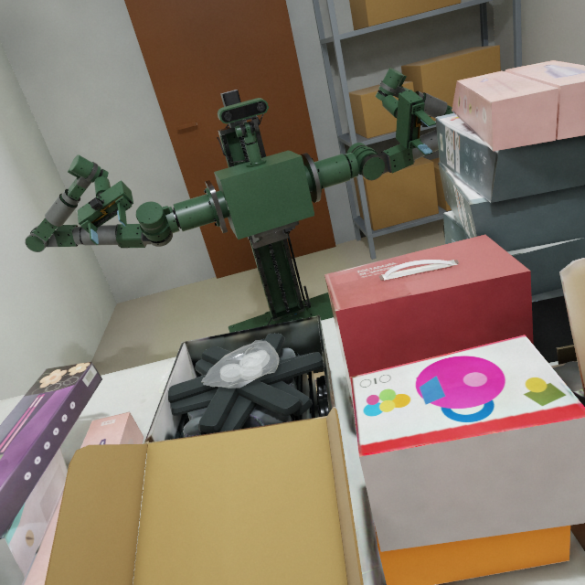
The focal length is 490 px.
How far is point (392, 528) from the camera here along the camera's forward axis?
0.489 meters

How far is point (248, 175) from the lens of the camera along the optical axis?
1516mm

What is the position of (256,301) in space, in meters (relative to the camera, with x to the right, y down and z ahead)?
(-0.214, 0.051, 2.888)

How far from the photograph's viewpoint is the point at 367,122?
272.3 cm

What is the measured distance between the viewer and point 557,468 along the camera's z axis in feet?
1.475

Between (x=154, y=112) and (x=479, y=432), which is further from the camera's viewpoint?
(x=154, y=112)

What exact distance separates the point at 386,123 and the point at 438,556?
8.406 feet

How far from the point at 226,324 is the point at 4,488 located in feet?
6.792

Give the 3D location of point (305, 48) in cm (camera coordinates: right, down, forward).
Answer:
(7.8, -142.6, 285.2)

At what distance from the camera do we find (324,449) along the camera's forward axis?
623 millimetres

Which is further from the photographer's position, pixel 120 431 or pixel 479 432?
pixel 120 431

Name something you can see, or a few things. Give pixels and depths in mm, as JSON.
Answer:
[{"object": "grey green box", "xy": [527, 224], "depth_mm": 750}, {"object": "purple hair tool box", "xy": [53, 388], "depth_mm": 831}, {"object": "pink boxes", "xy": [506, 118], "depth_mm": 662}]

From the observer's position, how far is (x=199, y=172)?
3.024 meters

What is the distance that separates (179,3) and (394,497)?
9.472 ft

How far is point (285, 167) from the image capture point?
153.8 centimetres

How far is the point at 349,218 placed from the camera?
3324 millimetres

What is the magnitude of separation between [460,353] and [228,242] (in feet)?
9.152

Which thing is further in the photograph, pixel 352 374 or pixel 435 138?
pixel 435 138
